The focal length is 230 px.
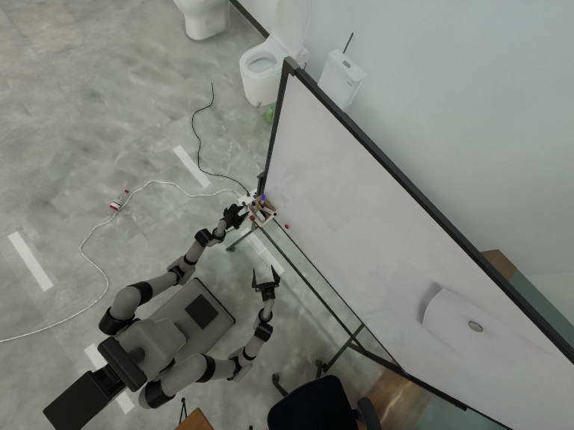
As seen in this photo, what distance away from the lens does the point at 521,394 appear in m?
0.577

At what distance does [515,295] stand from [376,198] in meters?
0.308

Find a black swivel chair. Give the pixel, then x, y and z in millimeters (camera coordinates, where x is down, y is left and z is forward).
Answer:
(298, 407), at (1163, -70, 1378)

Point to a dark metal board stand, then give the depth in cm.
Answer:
(378,360), 144.3 cm

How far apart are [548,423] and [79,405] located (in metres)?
1.233

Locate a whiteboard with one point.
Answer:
(510, 346)

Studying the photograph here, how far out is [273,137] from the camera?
74.8 cm

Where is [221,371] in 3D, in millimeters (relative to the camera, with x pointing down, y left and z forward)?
(630, 263, 918)

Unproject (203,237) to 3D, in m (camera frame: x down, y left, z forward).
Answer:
(0.095, 0.348, 0.953)

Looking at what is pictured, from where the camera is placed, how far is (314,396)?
4.628ft

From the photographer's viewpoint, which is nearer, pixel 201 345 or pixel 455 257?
pixel 455 257

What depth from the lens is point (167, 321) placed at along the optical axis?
1135mm

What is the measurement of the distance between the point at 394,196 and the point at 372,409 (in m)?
1.395

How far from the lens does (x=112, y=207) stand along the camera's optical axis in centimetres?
190.4

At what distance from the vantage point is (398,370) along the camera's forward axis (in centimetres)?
126.3

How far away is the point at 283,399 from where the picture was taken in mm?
1415

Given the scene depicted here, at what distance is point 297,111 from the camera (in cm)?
57.9

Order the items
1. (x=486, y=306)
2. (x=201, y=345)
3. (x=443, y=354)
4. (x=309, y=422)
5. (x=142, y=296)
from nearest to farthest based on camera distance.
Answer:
(x=486, y=306) < (x=443, y=354) < (x=142, y=296) < (x=309, y=422) < (x=201, y=345)

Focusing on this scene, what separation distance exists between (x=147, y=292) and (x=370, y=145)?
0.931m

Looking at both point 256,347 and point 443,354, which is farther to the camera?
point 256,347
